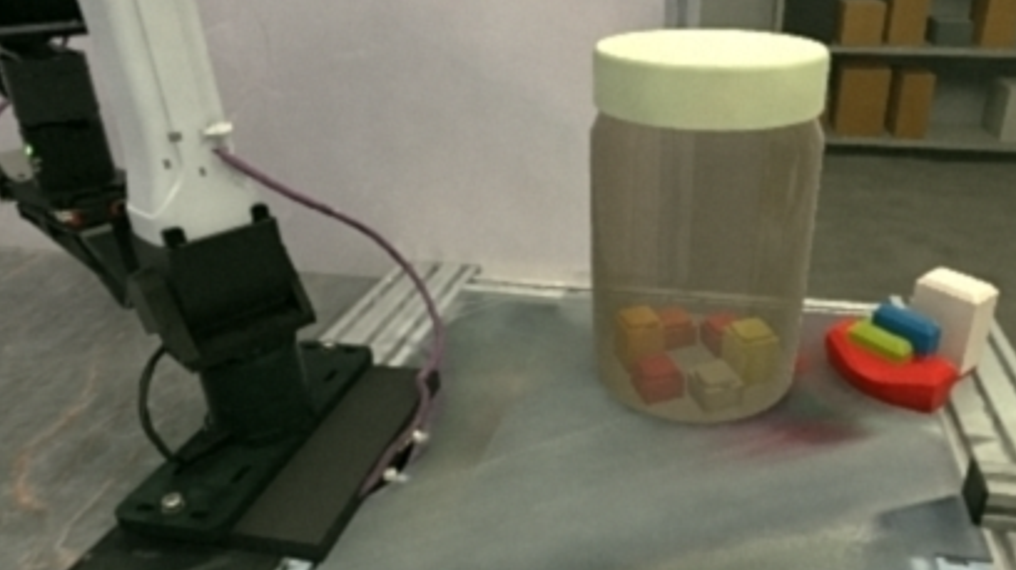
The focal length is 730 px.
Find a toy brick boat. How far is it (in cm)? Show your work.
Pixel: (917, 354)
Opposite edges: (851, 388), (993, 308)
Apparent span = sqrt((993 - 851)^2 + (388 - 308)^2) = 163 px
Real span: about 12.2 cm
Distance = focal length * real span / apparent span = 730 * 12.2 / 163 = 54.6 cm
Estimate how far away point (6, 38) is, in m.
0.542
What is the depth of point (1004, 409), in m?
0.559
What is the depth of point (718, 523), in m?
0.450
